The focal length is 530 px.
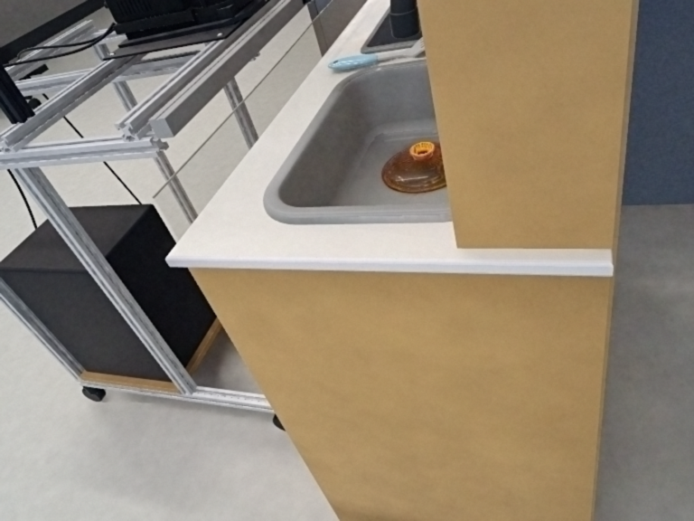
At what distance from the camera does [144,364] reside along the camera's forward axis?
882 mm

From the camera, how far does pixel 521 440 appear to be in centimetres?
41.5

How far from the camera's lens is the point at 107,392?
1.05 m

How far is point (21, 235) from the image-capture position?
167.7cm

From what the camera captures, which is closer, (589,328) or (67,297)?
(589,328)

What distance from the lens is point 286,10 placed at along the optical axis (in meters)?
0.70

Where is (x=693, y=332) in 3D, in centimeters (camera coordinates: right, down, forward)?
(53.7, 11.1, 82.1)

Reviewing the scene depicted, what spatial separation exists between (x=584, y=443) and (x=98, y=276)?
61.4cm

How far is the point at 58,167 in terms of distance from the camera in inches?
80.19

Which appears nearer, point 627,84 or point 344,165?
point 627,84

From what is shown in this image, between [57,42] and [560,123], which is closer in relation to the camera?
[560,123]

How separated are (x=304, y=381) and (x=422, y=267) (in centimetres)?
19.5

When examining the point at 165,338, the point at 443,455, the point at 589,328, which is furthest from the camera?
the point at 165,338

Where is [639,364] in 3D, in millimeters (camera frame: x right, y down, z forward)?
(443, 157, 804)

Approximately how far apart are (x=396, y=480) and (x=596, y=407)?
24.3 centimetres

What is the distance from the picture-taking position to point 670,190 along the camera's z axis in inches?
40.22

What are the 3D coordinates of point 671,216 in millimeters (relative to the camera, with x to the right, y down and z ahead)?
(623, -84, 1017)

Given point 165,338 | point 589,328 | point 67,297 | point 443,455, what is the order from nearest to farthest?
point 589,328
point 443,455
point 67,297
point 165,338

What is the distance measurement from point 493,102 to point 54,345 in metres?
0.93

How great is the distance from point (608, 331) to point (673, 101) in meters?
0.78

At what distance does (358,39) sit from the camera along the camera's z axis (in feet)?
2.04

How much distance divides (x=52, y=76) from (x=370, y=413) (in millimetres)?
730

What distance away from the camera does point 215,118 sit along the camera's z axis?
2.01m
